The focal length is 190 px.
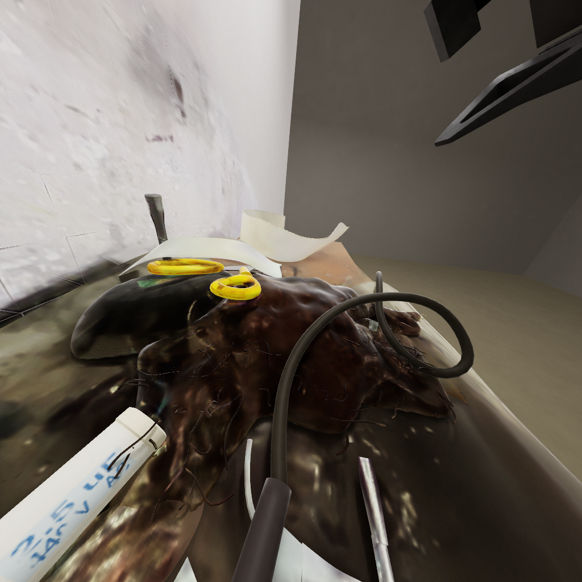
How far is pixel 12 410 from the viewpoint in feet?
0.419

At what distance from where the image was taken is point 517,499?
0.378ft

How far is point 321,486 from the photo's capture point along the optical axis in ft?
0.364

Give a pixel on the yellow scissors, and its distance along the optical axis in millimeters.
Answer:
(252, 291), 173 millimeters

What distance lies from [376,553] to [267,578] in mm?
49

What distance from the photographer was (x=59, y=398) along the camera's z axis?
0.137 meters

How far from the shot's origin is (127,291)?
20.3 centimetres

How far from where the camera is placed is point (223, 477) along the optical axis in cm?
10.9

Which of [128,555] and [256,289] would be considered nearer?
[128,555]

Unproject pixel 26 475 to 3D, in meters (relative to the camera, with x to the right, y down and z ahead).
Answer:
(-0.140, 0.097, 0.102)

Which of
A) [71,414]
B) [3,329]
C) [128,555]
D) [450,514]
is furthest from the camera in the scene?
[3,329]

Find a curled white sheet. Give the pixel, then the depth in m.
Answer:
(256,231), 0.424 m

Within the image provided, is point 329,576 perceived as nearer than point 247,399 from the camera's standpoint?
Yes

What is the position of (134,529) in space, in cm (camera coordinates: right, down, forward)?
(-7.1, 10.8, 8.7)

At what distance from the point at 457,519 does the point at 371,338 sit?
0.130 meters

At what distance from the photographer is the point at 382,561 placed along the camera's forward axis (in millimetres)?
81

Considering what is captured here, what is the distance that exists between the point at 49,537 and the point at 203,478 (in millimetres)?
54

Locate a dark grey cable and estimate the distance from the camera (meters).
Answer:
[267,539], 0.075 meters

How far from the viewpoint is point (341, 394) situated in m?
0.138

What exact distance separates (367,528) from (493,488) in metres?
0.088
